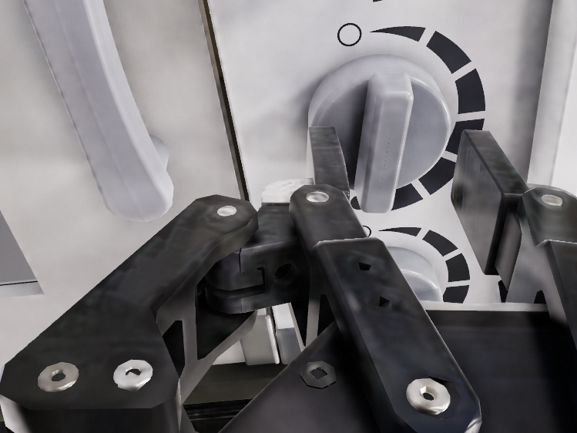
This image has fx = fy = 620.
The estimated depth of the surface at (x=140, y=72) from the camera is 18 cm.
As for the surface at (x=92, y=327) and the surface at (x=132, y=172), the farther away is the surface at (x=132, y=172).
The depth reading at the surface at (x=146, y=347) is 9 cm.
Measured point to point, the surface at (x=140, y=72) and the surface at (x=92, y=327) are 10 cm apart.
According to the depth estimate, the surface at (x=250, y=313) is 13 cm from the camera.
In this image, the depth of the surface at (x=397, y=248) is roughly 21 cm.
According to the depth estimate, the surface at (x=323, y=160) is 14 cm from the camera.
